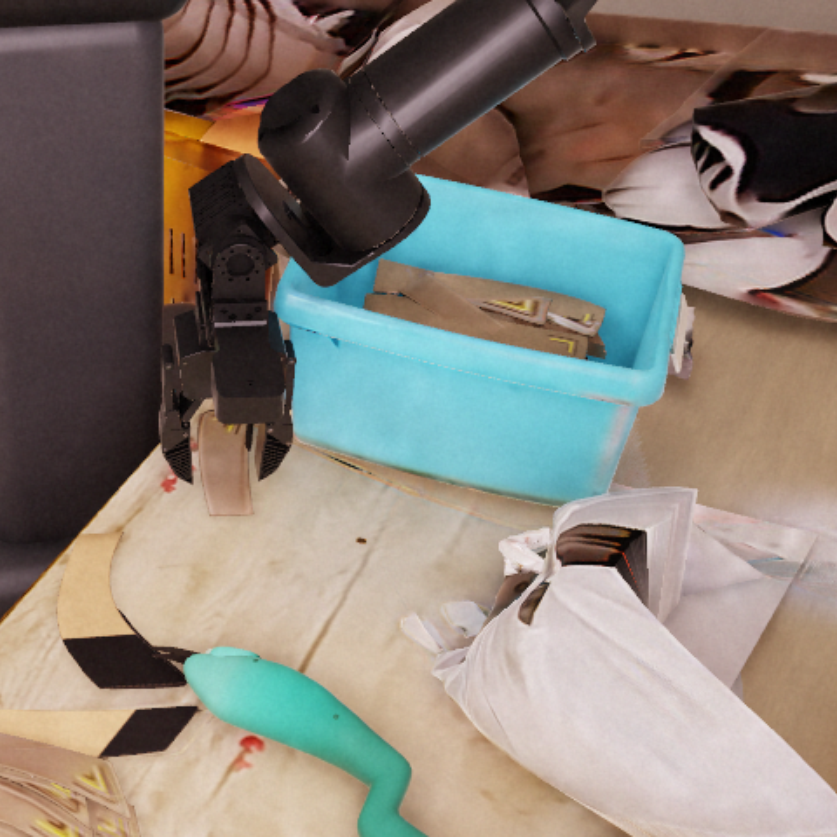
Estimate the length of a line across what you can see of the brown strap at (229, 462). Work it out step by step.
True span ≈ 4.2 cm
Edges: (199, 462), (248, 462)
Span in pixels = 248 − 199 = 49 px
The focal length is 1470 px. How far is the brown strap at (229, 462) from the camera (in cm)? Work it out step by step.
Depth = focal length × true span / span in pixels = 1470 × 4.2 / 49 = 126.0 cm
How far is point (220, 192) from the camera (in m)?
1.055
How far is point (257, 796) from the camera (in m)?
0.997
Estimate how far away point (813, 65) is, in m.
1.665
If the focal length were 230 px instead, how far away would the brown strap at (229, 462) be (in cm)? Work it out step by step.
Depth = focal length × true span / span in pixels = 230 × 4.2 / 49 = 19.7 cm
